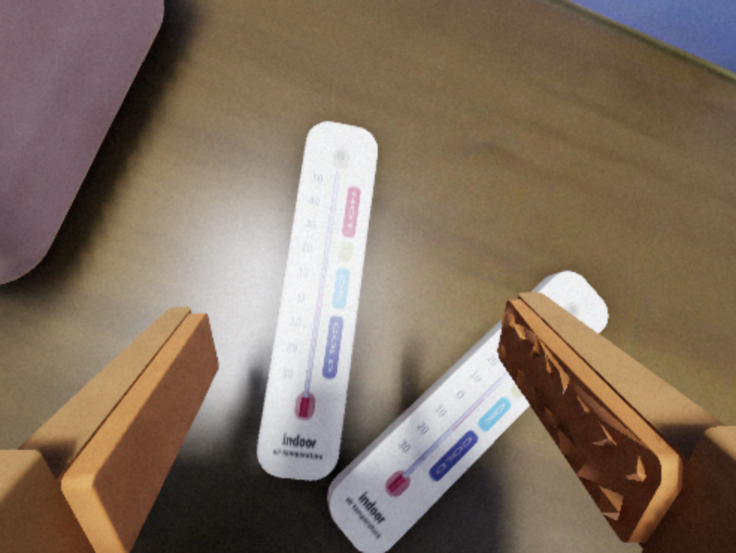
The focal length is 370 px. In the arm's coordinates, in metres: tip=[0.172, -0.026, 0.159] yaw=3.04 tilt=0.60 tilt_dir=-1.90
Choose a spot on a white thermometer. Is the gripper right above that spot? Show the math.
White thermometer: pixel (308, 372)
Where the gripper would land: (322, 342)
Gap right in the image: about -0.006 m
Gap up in the image: about -0.011 m
Image right, in the arm's axes = (cos(yaw), sin(yaw)) = (cos(3.04), sin(3.04)) = (-0.995, 0.101)
Image up, in the arm's axes = (-sin(yaw), cos(yaw)) = (-0.101, -0.995)
Move = gap right * image right + gap up * image up = -0.006 * (-0.995, 0.101) + (-0.011) * (-0.101, -0.995) = (0.007, 0.010) m
New position = tip + move = (0.172, -0.026) + (0.007, 0.010) = (0.179, -0.016) m
Distance to move = sqrt(0.007^2 + 0.010^2) = 0.012 m
Lined up (within 0.02 m)? 0.012 < 0.02, so yes
